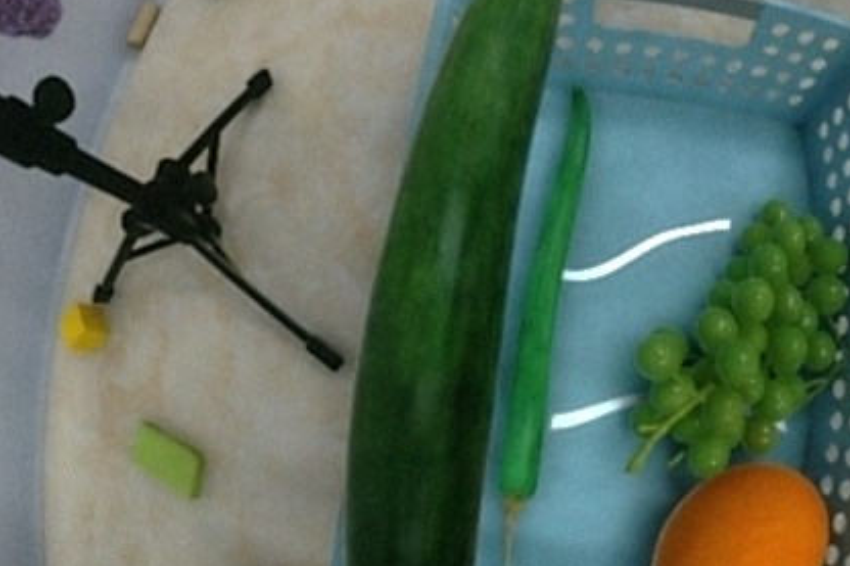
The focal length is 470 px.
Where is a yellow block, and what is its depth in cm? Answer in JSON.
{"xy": [84, 325], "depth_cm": 26.0}
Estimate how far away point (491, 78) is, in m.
0.100
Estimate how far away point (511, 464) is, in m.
0.189
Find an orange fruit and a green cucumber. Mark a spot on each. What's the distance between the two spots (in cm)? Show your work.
Orange fruit: at (710, 546), depth ≈ 13.1 cm
Green cucumber: at (511, 15), depth ≈ 10.4 cm
Offset in the image plane ≈ 18.4 cm
Depth offset = 13.1 − 10.4 = 2.7 cm
Straight-line distance = √(offset in the image plane² + depth offset²) = √(18.4² + 2.7²) = 18.6 cm
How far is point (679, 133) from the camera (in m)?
0.221
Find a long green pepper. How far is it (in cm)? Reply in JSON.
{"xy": [534, 403], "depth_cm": 19.3}
